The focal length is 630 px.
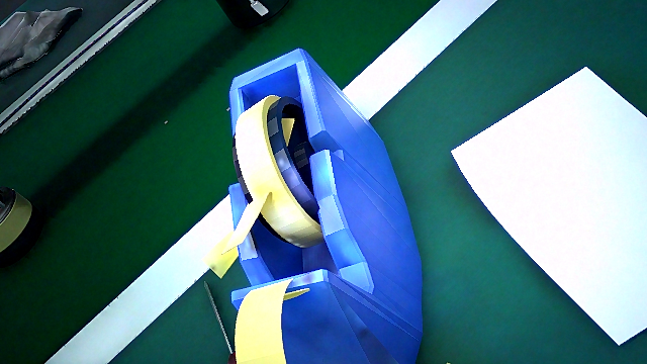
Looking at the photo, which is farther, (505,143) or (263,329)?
(505,143)

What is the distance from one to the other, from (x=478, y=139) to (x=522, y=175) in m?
0.043

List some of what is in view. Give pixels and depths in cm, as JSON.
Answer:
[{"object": "red screwdriver", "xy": [232, 353], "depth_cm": 37.5}]

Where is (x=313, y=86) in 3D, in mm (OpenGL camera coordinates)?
(-6, 56, -367)

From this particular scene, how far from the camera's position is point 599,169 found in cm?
34.5

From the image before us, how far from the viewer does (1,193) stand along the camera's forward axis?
1.850ft

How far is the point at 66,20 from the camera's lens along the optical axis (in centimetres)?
85.7

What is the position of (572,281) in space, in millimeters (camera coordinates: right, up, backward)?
(124, -50, -313)

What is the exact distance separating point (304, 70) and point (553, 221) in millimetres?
165

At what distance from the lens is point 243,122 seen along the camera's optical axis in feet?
1.097

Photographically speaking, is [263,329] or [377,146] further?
[377,146]

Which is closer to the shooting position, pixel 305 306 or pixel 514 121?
pixel 305 306

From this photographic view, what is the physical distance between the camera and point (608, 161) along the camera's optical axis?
345 millimetres

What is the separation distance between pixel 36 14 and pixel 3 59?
0.278 ft

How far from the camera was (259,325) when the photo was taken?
26.1 cm

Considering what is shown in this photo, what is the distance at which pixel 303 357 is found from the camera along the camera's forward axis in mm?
310

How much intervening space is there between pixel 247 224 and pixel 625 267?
185 mm

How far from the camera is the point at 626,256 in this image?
1.011 feet
